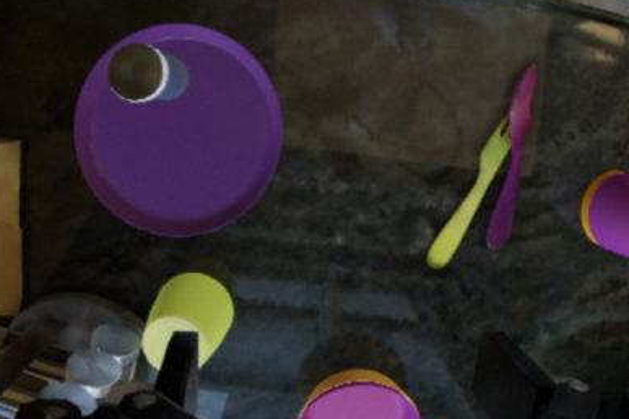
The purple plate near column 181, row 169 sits 19 inches from the camera.
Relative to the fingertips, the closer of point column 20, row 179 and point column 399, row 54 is point column 399, row 54.
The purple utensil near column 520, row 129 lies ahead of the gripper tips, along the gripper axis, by 11 inches.
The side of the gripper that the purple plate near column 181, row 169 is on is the left.
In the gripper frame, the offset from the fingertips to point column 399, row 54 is 4 inches to the right, 5 inches up and 12 inches forward.
